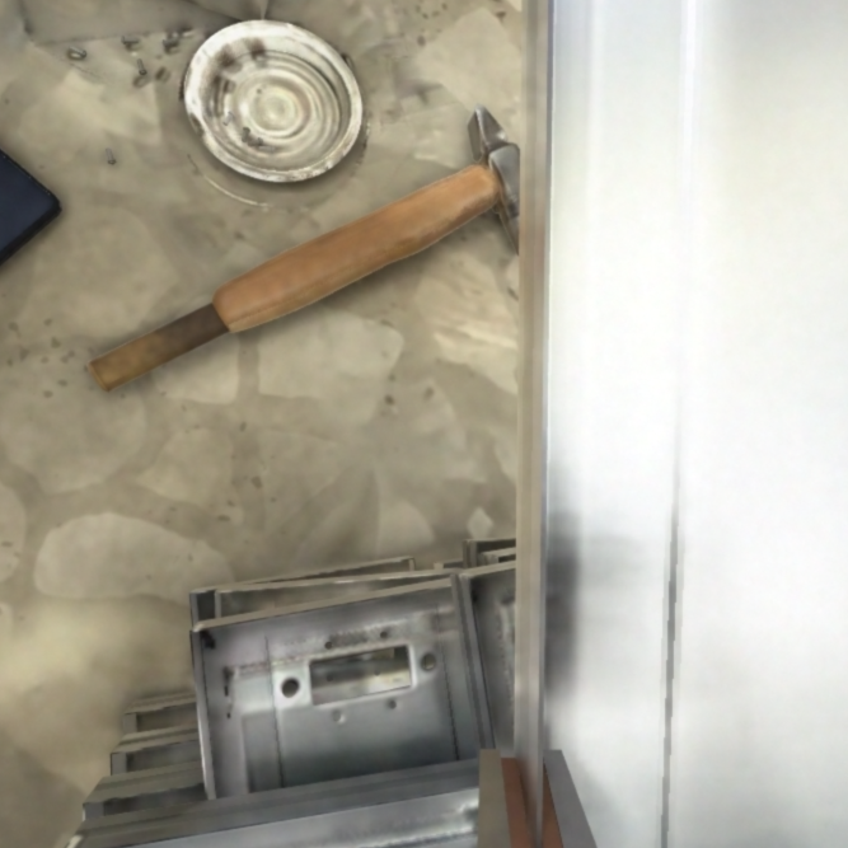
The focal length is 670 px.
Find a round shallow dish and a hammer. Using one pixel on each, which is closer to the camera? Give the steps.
Round shallow dish: pixel (287, 113), depth ~ 50.2 cm
Hammer: pixel (300, 276), depth ~ 45.4 cm
Compare the depths: 45.4 < 50.2
Closer: hammer
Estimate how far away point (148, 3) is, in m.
0.491
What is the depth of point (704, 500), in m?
0.126
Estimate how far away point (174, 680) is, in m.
0.435
